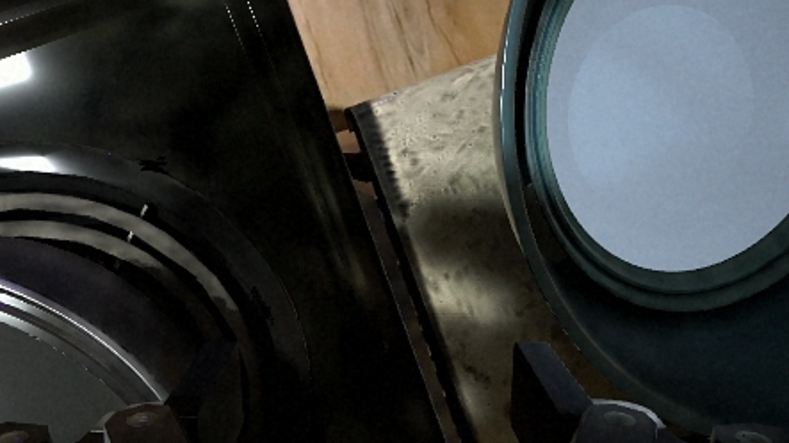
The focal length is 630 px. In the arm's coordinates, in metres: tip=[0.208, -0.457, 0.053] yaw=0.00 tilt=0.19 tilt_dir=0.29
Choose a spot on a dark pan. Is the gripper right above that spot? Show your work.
Dark pan: at (159, 356)
Spot straight below the gripper: (316, 265)
Gap right in the picture ≈ -0.063 m
Gap up in the picture ≈ -0.018 m
Picture right, in the arm's axes = (cos(yaw), sin(yaw)) = (cos(0.00), sin(0.00)) = (1.000, 0.000)
Picture up, in the arm's axes = (-sin(yaw), cos(yaw)) = (0.000, 1.000)
Move = gap right * picture right + gap up * picture up = -0.063 * (1.000, 0.000) + (-0.018) * (0.000, 1.000) = (-0.063, -0.018) m
Target = tip + move = (0.208, -0.457) + (-0.063, -0.018) = (0.145, -0.475) m
Distance to move = sqrt((-0.063)^2 + (-0.018)^2) = 0.066 m
Lined up (within 0.02 m)? 0.066 >= 0.02, so no
